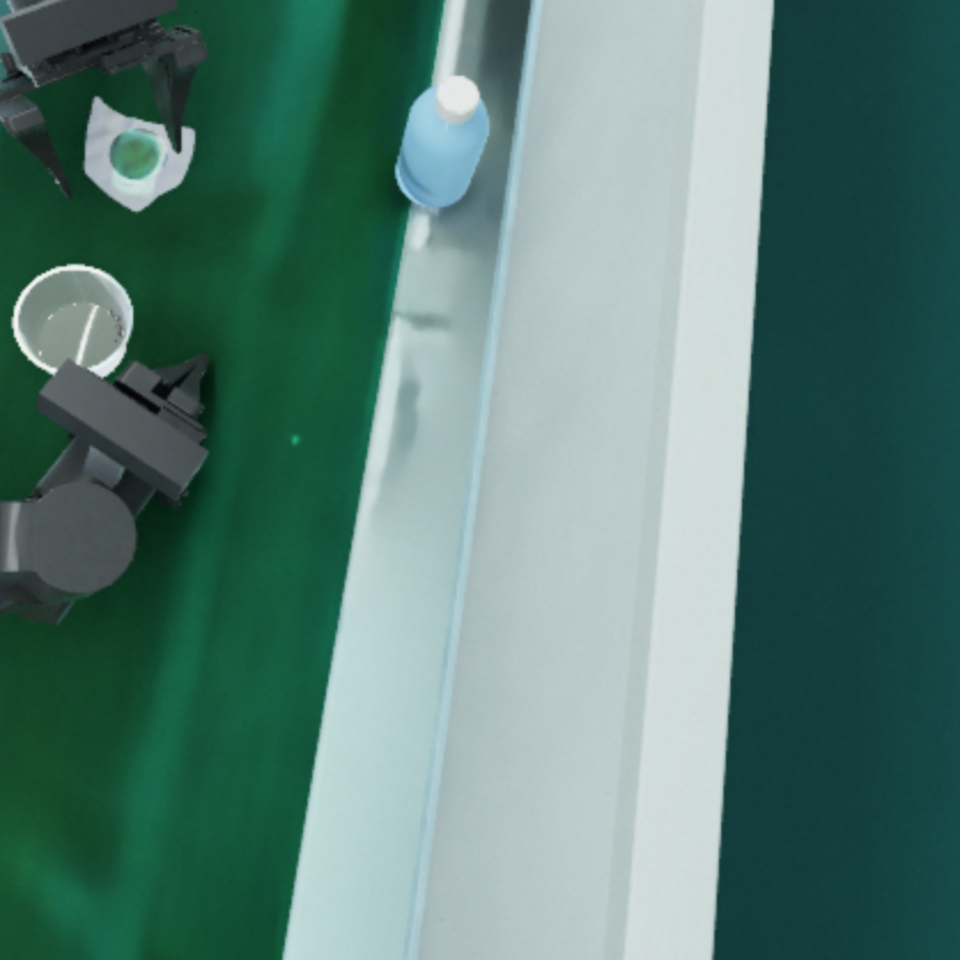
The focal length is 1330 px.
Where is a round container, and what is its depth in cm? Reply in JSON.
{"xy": [79, 327], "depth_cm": 88.6}
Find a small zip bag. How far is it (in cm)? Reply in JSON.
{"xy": [132, 155], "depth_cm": 92.8}
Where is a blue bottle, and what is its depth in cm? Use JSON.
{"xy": [432, 134], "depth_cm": 86.1}
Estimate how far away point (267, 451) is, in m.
0.886
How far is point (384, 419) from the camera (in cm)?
90.0
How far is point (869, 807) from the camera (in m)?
0.890
